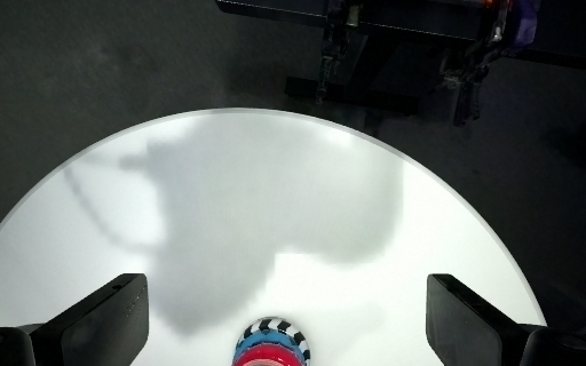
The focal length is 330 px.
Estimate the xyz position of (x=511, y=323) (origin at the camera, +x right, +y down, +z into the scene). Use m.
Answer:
(0.045, 0.029, 0.069)

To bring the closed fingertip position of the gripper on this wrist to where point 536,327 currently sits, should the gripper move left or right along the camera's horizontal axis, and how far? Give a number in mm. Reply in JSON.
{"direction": "right", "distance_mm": 55}

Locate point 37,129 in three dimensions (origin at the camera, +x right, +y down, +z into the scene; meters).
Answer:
(-1.231, -0.256, 1.597)

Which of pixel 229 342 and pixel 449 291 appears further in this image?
pixel 229 342

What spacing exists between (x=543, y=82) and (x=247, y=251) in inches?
64.05

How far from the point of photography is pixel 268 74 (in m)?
1.53

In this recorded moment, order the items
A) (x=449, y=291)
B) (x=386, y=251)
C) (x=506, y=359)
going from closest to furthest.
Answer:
(x=506, y=359), (x=449, y=291), (x=386, y=251)

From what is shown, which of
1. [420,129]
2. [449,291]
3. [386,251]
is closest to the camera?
[449,291]

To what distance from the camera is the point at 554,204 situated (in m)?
1.48

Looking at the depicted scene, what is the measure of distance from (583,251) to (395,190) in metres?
1.57

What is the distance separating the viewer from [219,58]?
5.050ft

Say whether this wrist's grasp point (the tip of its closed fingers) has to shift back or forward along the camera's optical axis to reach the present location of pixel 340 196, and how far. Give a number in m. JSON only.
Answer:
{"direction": "forward", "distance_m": 0.343}

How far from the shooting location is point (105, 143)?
47.4 cm

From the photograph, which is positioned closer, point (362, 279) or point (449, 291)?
point (449, 291)

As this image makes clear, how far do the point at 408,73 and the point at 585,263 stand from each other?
1.16m

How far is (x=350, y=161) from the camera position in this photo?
456 mm

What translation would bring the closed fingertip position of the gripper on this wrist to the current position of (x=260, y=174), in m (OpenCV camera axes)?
(-0.043, -0.048, 0.348)

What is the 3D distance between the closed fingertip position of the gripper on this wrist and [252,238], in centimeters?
35.9

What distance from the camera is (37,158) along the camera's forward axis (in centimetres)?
160.1

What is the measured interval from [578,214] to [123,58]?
86.37 inches

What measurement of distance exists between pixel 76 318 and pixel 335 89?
4.663ft

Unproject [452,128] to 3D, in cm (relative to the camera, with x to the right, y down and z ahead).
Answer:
(71.8, -24.4, 149.2)

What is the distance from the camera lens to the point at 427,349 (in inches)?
18.06

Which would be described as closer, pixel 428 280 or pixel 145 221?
pixel 428 280

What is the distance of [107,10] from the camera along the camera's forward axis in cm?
156.1

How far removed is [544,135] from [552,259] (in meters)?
0.55

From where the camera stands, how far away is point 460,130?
4.889ft
